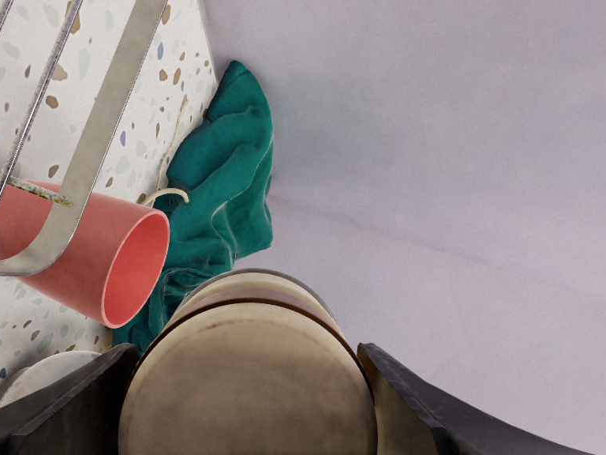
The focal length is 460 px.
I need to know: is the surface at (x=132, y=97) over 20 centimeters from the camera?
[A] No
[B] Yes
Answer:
B
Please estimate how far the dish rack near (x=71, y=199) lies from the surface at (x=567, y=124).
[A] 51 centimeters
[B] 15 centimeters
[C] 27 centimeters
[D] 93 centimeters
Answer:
A
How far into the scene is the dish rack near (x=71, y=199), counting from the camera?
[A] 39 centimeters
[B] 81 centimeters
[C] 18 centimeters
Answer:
C
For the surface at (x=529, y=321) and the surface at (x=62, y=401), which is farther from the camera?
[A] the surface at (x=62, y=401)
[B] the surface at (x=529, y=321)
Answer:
B
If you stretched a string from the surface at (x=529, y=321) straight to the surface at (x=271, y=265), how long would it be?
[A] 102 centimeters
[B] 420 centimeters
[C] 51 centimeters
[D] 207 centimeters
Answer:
C
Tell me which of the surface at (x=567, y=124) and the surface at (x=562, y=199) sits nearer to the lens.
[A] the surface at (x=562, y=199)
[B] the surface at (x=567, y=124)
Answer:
B
